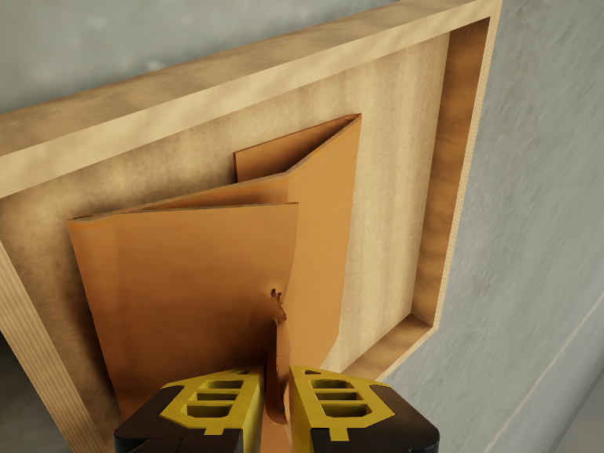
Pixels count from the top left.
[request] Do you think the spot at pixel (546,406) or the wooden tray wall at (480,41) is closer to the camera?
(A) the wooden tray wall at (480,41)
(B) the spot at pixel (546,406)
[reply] (A) the wooden tray wall at (480,41)
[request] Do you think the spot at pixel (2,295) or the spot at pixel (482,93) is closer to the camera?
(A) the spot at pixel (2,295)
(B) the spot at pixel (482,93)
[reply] (A) the spot at pixel (2,295)
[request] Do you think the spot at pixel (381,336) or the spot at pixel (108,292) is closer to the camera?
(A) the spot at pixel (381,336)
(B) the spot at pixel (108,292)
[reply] (B) the spot at pixel (108,292)
